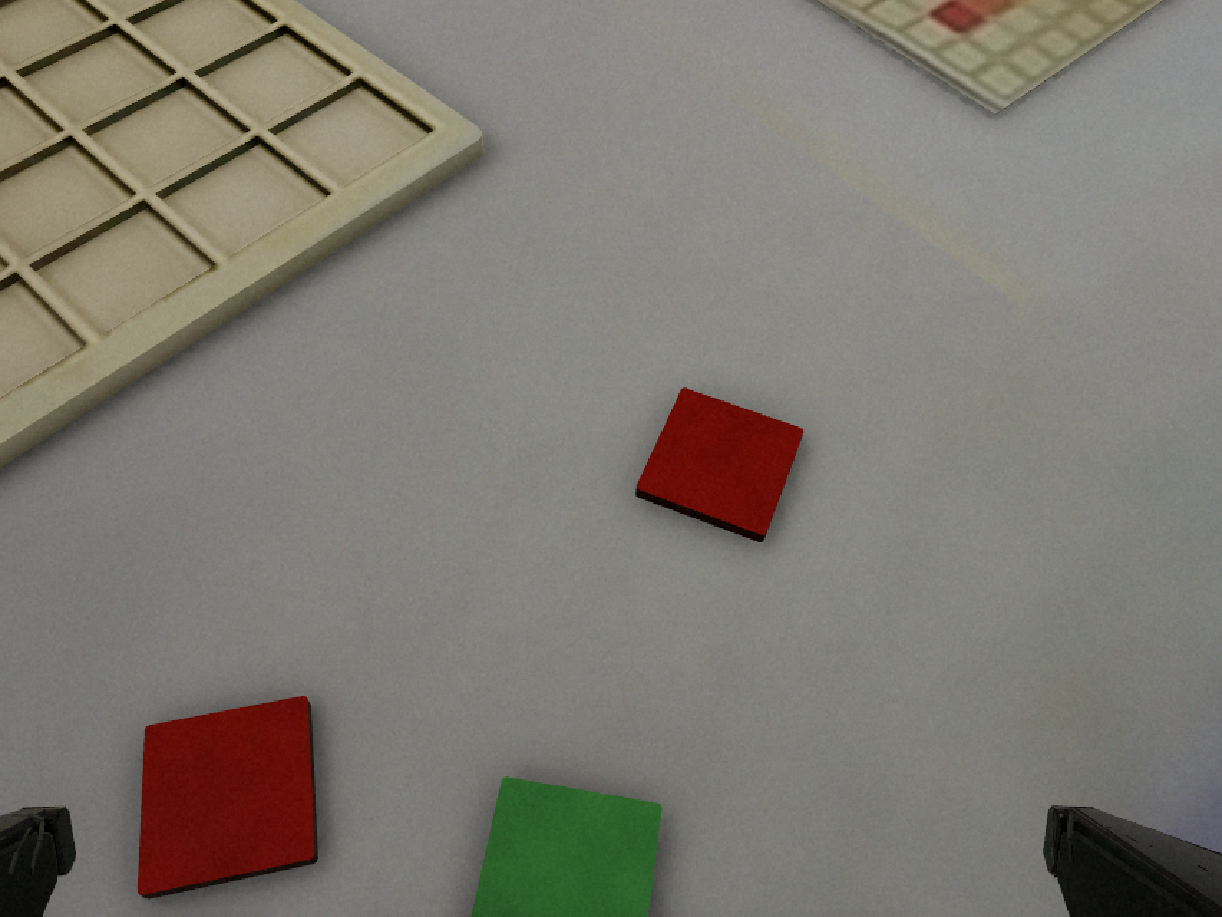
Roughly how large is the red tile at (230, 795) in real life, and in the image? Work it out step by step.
Physical span ≈ 2.5 cm
Opposite edges: (140, 813), (313, 780)
Apparent span = √((313 − 140)² + (813 − 780)²) = 176 px
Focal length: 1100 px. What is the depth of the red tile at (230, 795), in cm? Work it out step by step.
Distance from the camera = focal length × physical span / apparent span = 1100 × 2.5 / 176 = 15.6 cm
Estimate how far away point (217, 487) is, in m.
0.198
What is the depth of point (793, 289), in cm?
23.2
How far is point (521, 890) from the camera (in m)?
0.157
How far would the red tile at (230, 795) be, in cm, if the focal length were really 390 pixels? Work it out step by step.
Distance from the camera = focal length × physical span / apparent span = 390 × 2.5 / 176 = 5.5 cm
